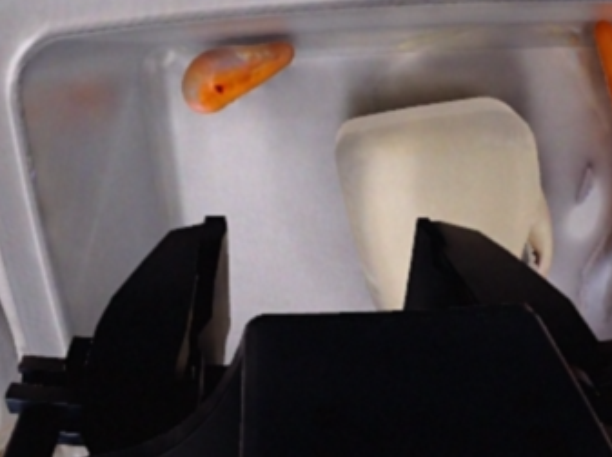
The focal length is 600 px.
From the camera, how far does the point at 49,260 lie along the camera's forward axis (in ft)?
0.47

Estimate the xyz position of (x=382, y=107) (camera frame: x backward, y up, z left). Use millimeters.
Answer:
(-186, 38, -25)

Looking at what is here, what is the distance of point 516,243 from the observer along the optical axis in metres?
0.17

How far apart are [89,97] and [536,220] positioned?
137 millimetres

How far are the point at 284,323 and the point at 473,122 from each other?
120 mm

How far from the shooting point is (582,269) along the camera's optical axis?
20.2 cm

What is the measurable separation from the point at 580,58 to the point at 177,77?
133 millimetres

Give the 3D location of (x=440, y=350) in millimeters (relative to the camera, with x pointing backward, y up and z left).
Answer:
(-49, -11, -11)

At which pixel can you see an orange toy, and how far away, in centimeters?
(224,84), 17.0 centimeters

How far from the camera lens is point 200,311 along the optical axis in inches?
3.63

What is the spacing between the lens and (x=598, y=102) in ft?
0.58

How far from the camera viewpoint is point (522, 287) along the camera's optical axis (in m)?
0.10

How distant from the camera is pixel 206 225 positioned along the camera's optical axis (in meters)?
0.11

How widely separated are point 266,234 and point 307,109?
4.7 centimetres

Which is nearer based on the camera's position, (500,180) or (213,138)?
(500,180)

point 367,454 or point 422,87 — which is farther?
point 422,87

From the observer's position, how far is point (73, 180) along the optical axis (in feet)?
0.49

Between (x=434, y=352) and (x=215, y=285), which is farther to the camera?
(x=215, y=285)
